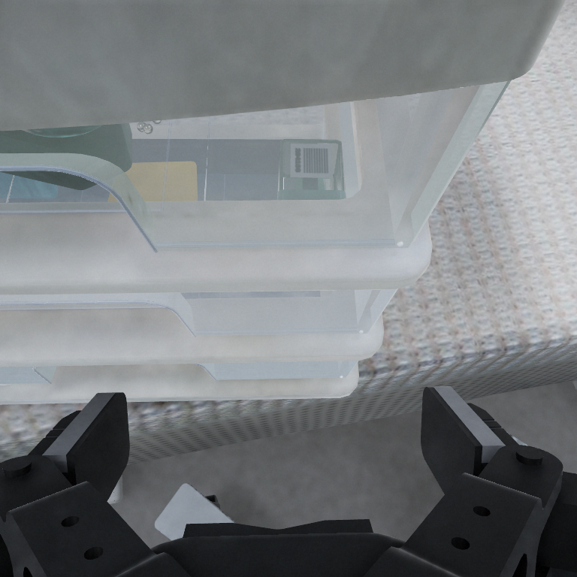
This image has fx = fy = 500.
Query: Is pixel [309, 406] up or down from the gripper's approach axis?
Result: down
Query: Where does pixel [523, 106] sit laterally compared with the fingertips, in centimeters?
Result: 15.9 right
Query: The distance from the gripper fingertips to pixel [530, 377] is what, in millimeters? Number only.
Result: 249
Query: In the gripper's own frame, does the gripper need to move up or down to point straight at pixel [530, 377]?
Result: down
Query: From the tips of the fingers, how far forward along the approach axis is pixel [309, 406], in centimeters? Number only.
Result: 12.6
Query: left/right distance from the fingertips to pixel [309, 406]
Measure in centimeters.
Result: 1.9 right
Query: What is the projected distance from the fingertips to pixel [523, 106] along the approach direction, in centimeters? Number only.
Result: 18.6
